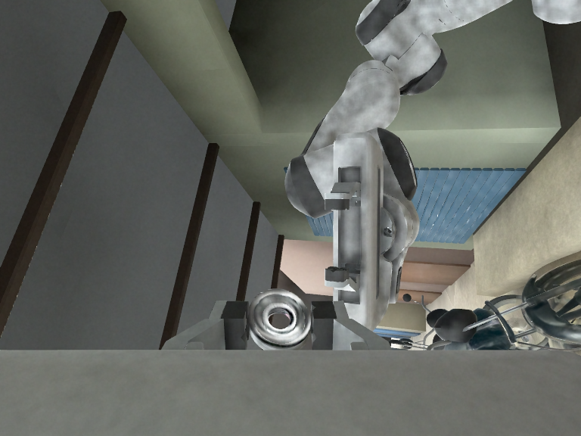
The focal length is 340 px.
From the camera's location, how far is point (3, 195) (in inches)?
59.75

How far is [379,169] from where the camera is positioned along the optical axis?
0.368m

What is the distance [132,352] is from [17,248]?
1849 mm

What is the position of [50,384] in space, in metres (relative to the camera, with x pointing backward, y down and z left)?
(-0.090, 0.044, 0.063)

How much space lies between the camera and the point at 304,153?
21.92 inches

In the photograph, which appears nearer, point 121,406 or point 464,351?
point 121,406

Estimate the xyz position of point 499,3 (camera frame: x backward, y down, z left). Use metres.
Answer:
(-0.559, -0.352, -0.344)

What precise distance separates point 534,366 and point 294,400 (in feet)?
0.227

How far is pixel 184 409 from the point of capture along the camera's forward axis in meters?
0.082

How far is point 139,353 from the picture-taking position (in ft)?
0.336

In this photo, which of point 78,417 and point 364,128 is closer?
point 78,417

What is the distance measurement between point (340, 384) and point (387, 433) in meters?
0.017

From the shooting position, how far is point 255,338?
0.157m

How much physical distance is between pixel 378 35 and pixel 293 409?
2.436 feet

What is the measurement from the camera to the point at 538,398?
85 millimetres

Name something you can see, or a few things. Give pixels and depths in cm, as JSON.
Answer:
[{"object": "ball bearing", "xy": [298, 322], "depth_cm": 15.6}]

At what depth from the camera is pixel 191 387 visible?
0.291ft

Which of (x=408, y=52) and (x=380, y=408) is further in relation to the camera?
(x=408, y=52)
